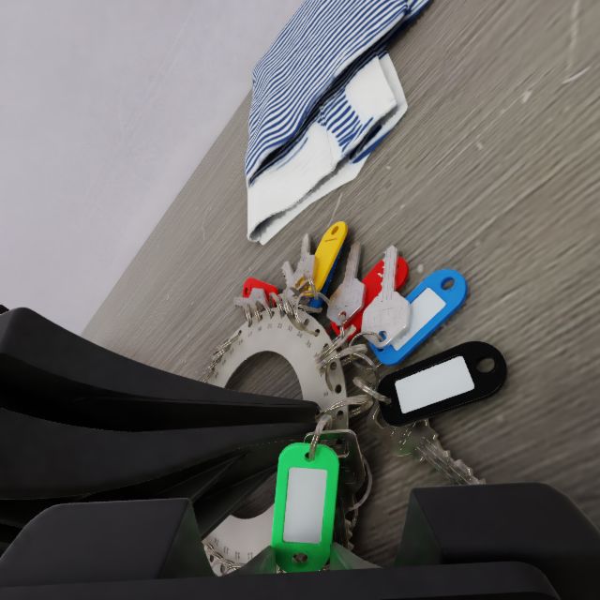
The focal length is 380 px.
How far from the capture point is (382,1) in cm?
26.6

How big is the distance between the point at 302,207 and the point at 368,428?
16.6cm

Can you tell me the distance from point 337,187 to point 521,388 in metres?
0.170

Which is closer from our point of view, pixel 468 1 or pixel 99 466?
pixel 99 466

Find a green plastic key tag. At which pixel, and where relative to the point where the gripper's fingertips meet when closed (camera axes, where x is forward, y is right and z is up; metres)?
(298, 484), offset (-0.005, -0.001, 0.029)

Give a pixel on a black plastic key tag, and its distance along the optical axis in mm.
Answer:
(448, 381), 138 mm

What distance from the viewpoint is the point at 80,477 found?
103 mm

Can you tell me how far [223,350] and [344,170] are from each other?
143mm

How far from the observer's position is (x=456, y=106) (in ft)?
0.640

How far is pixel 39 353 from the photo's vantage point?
4.54 inches

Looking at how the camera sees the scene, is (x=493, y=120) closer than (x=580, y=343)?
No

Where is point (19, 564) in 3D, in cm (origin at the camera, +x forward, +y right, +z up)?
(4.0, -3.0, -2.8)

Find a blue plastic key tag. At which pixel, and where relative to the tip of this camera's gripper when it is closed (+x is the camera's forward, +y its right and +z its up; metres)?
(428, 312), offset (0.017, 0.054, 0.090)

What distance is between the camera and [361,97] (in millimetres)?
249

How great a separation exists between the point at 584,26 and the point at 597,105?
0.045 m

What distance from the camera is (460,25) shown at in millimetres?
216

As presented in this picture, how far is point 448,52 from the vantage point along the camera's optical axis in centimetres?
21.5

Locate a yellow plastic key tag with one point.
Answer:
(328, 253)

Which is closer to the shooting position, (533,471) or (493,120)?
(533,471)

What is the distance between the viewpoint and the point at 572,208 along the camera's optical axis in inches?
5.25

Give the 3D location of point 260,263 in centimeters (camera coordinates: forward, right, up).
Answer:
(29.2, -3.1, 2.8)
